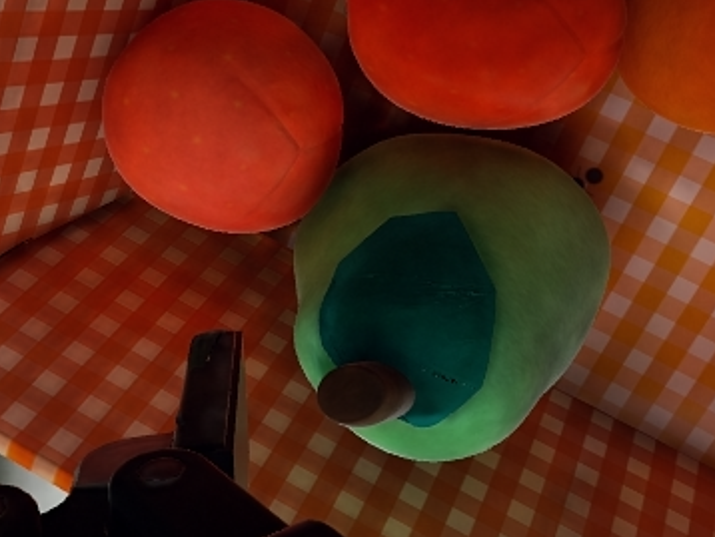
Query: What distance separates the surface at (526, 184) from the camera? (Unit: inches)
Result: About 8.4 inches.
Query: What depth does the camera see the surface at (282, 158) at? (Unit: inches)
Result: About 8.6 inches.
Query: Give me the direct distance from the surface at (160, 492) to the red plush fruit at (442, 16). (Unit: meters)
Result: About 0.113 meters.
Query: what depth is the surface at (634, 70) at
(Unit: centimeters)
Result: About 20.7 centimeters.
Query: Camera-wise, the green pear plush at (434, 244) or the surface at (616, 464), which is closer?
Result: The green pear plush at (434, 244).
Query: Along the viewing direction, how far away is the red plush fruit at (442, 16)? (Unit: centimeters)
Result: About 19.7 centimeters.
